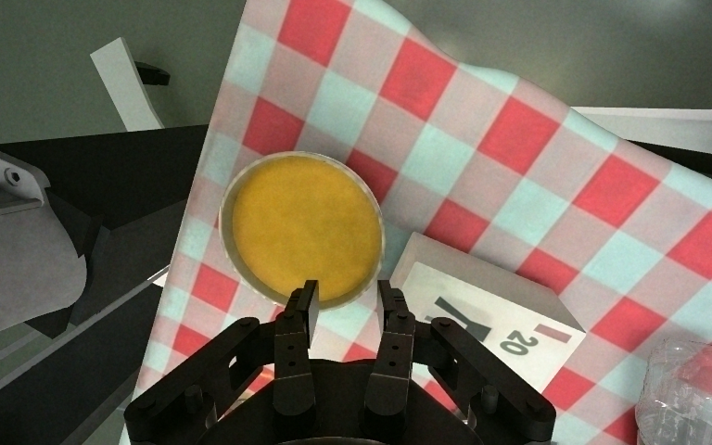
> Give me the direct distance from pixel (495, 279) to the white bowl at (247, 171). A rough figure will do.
7 inches
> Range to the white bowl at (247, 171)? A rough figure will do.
8 inches
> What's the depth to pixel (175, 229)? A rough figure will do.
17 inches
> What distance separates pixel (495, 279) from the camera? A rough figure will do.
9 inches
